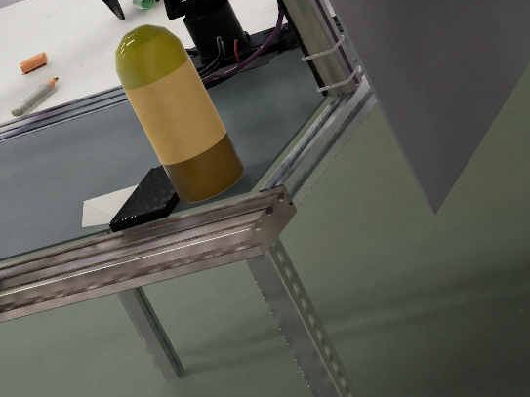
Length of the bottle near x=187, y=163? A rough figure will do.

About 0.2 metres.

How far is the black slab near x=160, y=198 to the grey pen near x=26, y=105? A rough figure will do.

About 0.7 metres.

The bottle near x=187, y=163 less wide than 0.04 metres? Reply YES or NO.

NO.

